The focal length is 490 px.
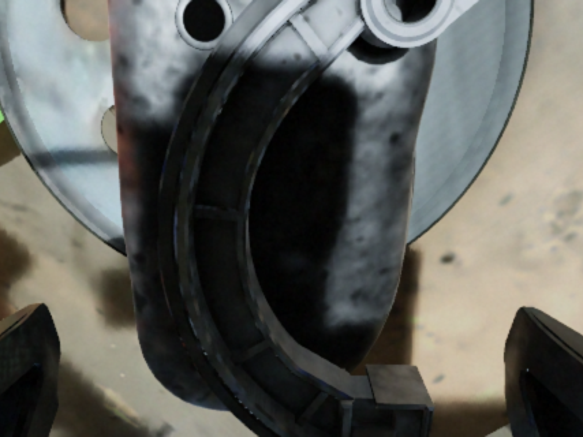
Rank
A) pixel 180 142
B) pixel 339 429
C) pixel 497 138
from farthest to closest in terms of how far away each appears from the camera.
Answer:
pixel 497 138
pixel 339 429
pixel 180 142

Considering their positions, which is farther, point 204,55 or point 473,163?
point 473,163

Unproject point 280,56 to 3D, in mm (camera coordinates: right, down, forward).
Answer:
(-2, -34, 103)

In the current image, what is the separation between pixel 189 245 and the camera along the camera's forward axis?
110 mm

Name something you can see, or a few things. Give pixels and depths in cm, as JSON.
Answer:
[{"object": "brake shoe", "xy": [210, 212], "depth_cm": 11.1}]

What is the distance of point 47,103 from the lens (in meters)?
0.17

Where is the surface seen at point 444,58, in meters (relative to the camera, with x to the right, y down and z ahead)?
(0.053, -0.055, 0.171)

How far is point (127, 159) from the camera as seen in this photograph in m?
0.13

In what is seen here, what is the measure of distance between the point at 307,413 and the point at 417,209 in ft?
0.30

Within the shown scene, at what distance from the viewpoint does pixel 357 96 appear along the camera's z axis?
0.401 feet

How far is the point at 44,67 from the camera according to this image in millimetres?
168

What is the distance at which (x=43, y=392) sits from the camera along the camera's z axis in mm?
93

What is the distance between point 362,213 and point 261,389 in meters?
0.06

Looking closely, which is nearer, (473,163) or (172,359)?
(172,359)

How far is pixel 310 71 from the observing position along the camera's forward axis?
4.03 inches

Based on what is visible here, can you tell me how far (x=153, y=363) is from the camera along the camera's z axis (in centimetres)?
14.8

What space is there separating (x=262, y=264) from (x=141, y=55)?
0.208 ft

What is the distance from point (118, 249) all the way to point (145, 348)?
56 mm
